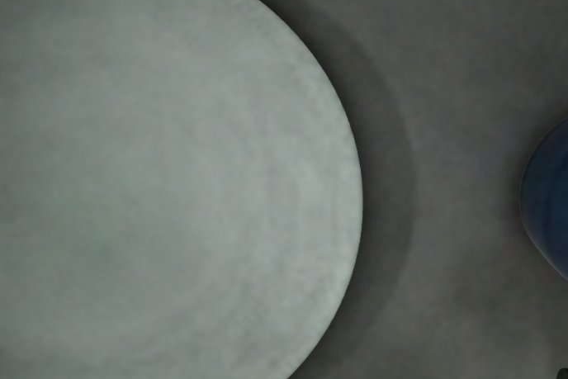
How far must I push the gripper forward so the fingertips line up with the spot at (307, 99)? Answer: 82mm
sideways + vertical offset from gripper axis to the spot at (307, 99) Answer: right 5mm, then up 21mm
